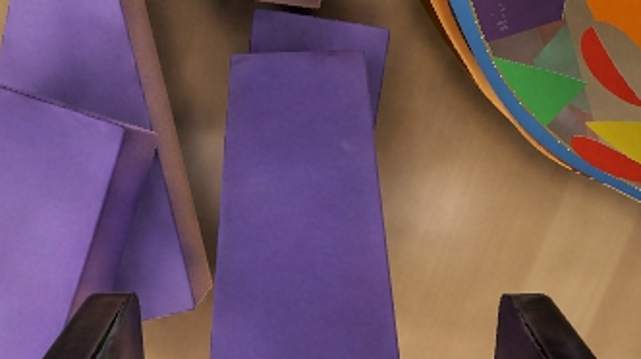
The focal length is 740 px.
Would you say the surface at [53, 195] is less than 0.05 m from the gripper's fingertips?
no
